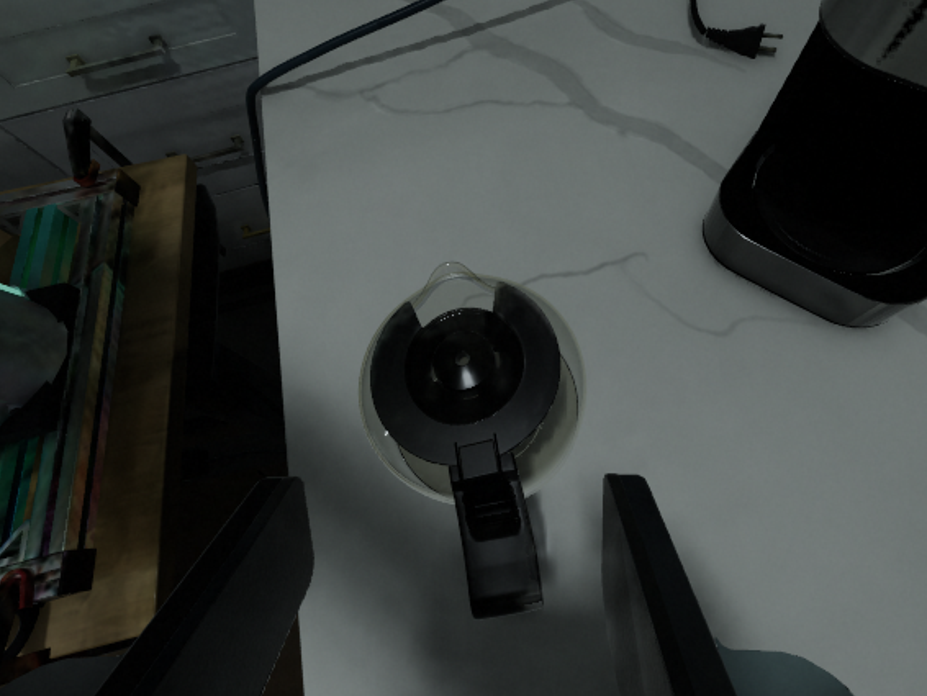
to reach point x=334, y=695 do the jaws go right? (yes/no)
No
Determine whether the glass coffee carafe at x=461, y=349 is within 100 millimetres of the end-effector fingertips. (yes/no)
No
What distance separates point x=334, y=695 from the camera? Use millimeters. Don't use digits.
Two hundred sixty-one millimetres
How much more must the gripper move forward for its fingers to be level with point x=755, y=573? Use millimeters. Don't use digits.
One hundred forty-one millimetres
